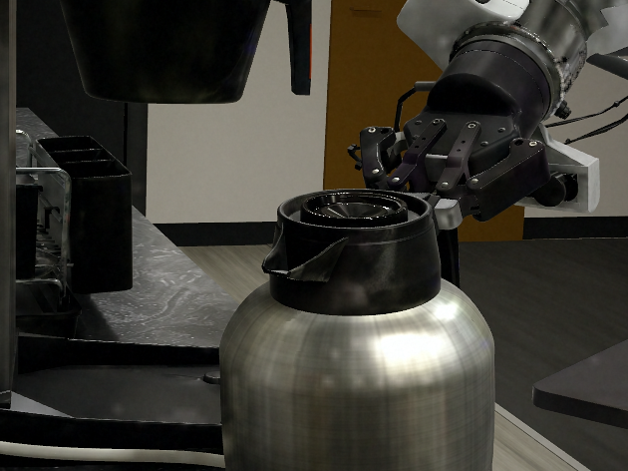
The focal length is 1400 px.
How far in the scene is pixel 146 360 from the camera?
47.06 inches

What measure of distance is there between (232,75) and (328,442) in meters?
0.343

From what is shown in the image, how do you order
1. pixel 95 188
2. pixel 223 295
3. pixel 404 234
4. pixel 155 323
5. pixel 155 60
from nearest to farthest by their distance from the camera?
pixel 404 234 → pixel 155 60 → pixel 95 188 → pixel 155 323 → pixel 223 295

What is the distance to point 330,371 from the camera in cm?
76.0

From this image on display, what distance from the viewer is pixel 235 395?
79.9cm

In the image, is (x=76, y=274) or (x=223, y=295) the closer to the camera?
(x=76, y=274)

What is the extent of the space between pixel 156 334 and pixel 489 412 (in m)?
0.586

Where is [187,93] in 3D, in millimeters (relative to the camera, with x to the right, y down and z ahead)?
(-90, -101, 995)

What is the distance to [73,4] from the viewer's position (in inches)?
38.97

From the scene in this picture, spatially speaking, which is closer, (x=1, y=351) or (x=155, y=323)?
(x=1, y=351)

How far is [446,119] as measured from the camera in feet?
3.061

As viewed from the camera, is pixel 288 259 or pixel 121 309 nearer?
pixel 288 259

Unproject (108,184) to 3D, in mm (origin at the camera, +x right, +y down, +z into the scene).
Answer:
(-189, -47, 1283)

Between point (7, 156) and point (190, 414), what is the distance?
0.810 ft

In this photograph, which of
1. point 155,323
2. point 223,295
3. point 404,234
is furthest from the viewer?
point 223,295

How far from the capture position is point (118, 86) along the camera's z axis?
39.14 inches

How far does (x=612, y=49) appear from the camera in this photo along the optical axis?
995 mm

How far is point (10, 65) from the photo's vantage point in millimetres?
986

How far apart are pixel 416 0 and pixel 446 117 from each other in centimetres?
9.3

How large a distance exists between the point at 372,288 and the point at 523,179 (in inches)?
6.22

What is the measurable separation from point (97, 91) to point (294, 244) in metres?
0.288

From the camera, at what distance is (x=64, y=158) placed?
1429mm

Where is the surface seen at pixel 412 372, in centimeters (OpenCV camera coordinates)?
(5.3, 7.5, 76.2)
